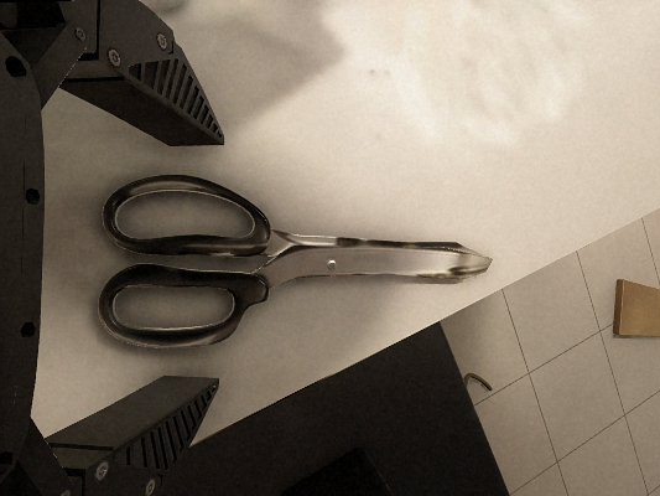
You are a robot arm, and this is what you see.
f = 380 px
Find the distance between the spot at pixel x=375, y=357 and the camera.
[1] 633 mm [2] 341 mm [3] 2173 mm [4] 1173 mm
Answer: 1
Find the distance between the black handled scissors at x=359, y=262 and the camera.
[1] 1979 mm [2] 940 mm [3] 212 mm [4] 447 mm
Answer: 3
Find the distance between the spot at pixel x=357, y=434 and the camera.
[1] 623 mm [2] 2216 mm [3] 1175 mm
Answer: 1
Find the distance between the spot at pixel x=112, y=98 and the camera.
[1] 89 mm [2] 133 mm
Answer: 2
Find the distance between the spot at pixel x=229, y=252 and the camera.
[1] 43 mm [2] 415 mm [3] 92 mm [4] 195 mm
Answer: 4
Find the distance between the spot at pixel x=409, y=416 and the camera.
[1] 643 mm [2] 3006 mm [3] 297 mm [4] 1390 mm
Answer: 1
